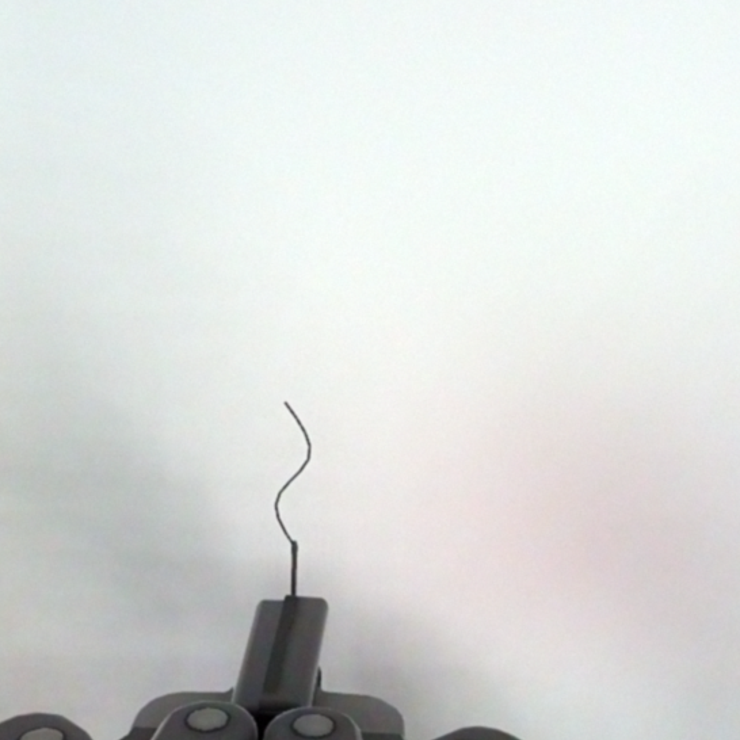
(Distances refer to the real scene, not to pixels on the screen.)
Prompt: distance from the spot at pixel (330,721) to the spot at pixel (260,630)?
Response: roughly 3.2 centimeters

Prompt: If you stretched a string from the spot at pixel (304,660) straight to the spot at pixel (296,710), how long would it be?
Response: approx 1.6 centimeters

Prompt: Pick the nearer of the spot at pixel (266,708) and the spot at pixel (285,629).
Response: The spot at pixel (266,708) is closer to the camera.

